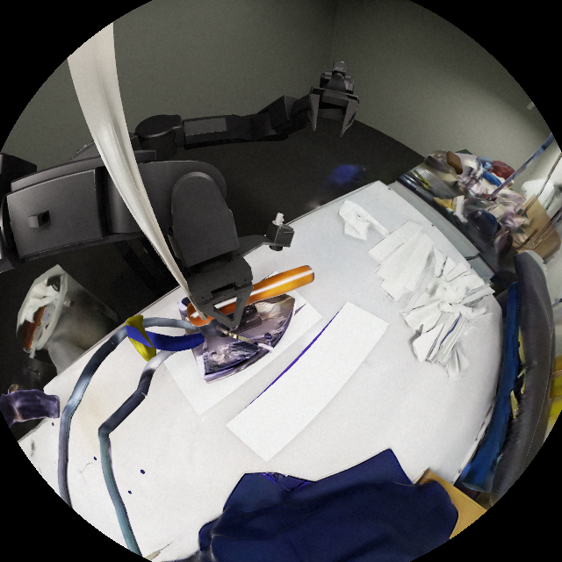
Depth reading at the iron @ <239, 343>? Reply in plain English. -> Measured from the camera, the iron @ <239, 343> is 320 millimeters away.
Work out how far the crumpled white cloth @ <358, 219> is from the camera's viewpoint. Reply in plain English. -> Looking through the camera, the crumpled white cloth @ <358, 219> is about 551 millimeters away.
How far back from the lens is the spot at <270, 232>? Reply in plain English. -> In camera coordinates, the spot at <270, 232> has a depth of 254 millimeters.
From where this photo was taken, how far away is the spot at <303, 362>? Reply in plain English. -> The picture puts the spot at <303, 362> at a depth of 357 millimeters.
What's the 3D distance the iron @ <239, 343> to the crumpled white cloth @ <358, 219>? Reply in plain English. -> The iron @ <239, 343> and the crumpled white cloth @ <358, 219> are 454 millimeters apart.
Which is closer to where the photo was taken from, the spot at <282, 477> or the spot at <206, 175>? Reply in plain English. -> Measured from the camera, the closer of the spot at <282, 477> and the spot at <206, 175> is the spot at <206, 175>.
